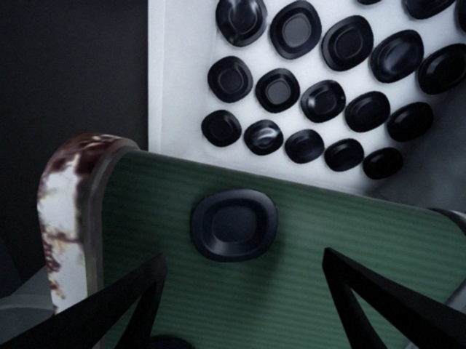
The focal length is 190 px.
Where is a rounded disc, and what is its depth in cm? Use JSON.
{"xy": [248, 212], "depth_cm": 13.8}
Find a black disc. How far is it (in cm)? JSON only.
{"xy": [302, 20], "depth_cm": 24.5}
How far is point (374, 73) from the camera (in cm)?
27.4
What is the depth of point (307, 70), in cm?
28.4
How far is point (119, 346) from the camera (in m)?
0.080
